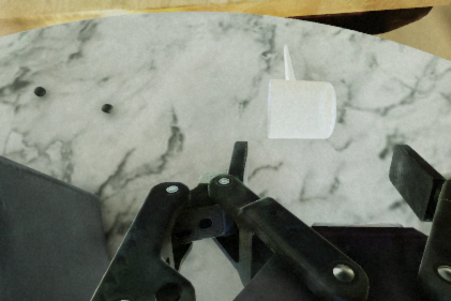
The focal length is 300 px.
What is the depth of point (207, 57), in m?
0.281
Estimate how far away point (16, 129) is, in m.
0.245
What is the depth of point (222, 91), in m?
0.267
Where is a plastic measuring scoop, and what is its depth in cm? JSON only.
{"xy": [307, 115], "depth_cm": 21.4}
